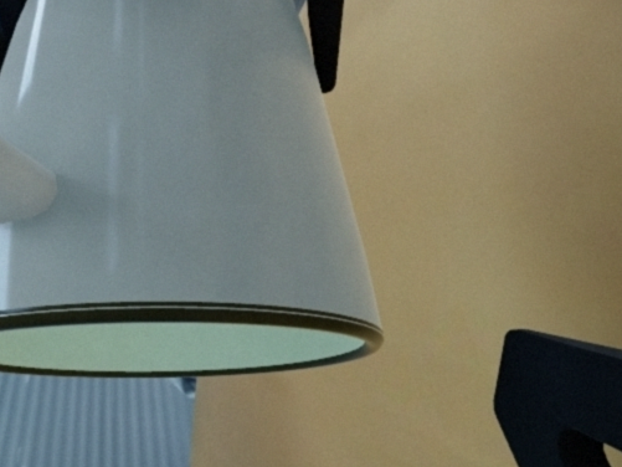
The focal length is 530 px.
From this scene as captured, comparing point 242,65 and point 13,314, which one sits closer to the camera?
point 13,314

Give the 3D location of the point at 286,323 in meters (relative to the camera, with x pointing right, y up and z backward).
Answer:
(-0.004, -0.011, -0.066)

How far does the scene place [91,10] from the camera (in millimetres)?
78

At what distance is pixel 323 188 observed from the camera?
0.08 m

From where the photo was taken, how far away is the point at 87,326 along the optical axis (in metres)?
0.12

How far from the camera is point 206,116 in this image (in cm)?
7.2

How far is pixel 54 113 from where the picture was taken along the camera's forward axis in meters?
0.07

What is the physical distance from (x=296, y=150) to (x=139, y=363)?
7.4 centimetres

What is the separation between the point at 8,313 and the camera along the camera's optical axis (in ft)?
0.19

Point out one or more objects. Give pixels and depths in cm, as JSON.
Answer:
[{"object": "white mug", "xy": [99, 127], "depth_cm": 6.7}]

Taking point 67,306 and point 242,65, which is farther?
point 242,65

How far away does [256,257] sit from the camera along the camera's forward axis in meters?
0.07

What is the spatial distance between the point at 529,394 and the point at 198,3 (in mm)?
75

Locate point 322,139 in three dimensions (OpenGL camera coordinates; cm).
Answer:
(0.1, 1.5, -8.8)

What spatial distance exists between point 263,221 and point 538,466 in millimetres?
49

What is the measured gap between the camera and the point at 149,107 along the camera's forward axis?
0.07 m

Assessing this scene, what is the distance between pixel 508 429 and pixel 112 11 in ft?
0.28
